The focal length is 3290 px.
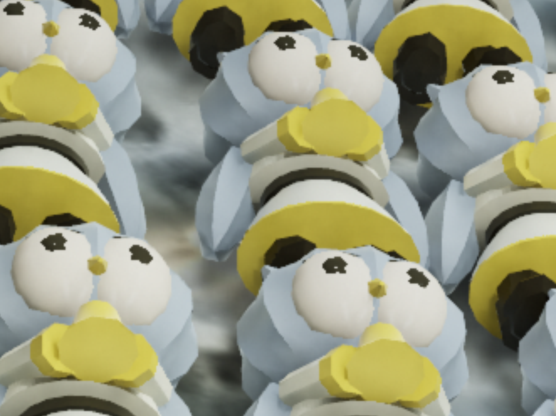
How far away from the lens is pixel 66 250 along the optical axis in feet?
1.302

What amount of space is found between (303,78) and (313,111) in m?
0.014

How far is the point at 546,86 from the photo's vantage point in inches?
18.56

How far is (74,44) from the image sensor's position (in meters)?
0.455

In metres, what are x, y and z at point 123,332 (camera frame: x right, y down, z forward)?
(-0.018, 0.015, 0.382)

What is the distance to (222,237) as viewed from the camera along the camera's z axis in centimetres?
44.8

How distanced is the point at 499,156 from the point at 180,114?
0.213 ft

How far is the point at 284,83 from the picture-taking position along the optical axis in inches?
18.19

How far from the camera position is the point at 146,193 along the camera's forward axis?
1.575 feet

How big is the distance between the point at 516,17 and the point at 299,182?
0.090 metres

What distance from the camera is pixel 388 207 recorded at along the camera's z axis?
45.8 centimetres

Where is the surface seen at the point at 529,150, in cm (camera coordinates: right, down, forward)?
(3.5, -0.8, 45.8)

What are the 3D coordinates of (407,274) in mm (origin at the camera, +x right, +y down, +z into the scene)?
(16, 8, 408)

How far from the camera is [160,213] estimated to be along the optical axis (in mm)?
475

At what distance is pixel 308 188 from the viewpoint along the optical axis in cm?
44.5
